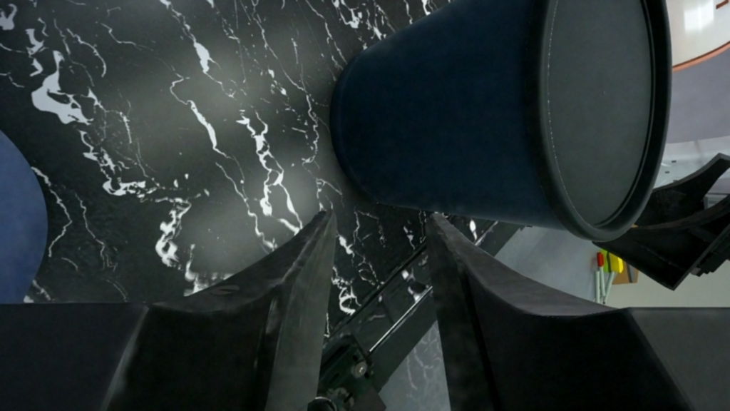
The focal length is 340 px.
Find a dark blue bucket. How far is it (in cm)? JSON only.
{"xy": [507, 78], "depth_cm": 21.5}
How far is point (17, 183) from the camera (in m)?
0.173
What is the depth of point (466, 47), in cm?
24.3
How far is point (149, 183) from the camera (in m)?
0.315
